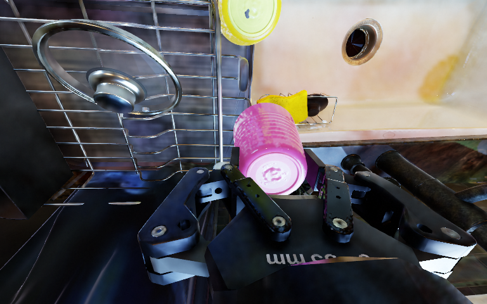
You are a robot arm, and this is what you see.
claw alignment to the sink side sprayer seen at (355, 160) ... 24 cm right / 12 cm down
alignment offset from the gripper's centerline to the faucet spout ... 35 cm right / 11 cm down
fingertip-to-pot lid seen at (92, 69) distance ... 22 cm
fingertip approach offset of the sink side sprayer seen at (355, 160) ... 21 cm
